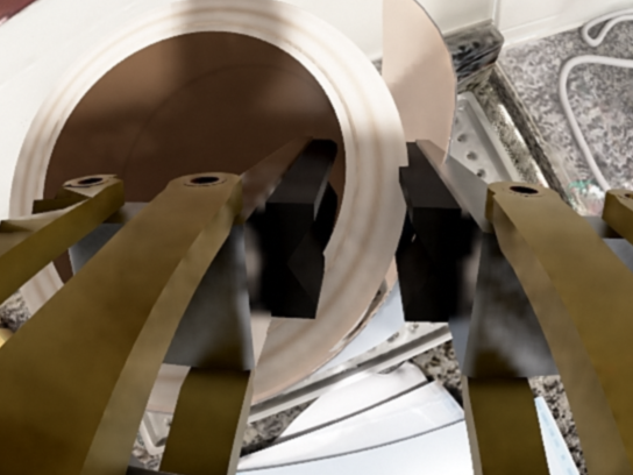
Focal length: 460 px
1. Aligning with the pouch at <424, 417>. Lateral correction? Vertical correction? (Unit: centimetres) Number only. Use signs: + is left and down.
-4.7, +20.5
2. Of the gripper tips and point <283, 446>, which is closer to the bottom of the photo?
point <283, 446>
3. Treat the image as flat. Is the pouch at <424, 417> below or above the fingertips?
below
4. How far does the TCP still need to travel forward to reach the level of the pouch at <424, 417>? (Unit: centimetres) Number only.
12.1
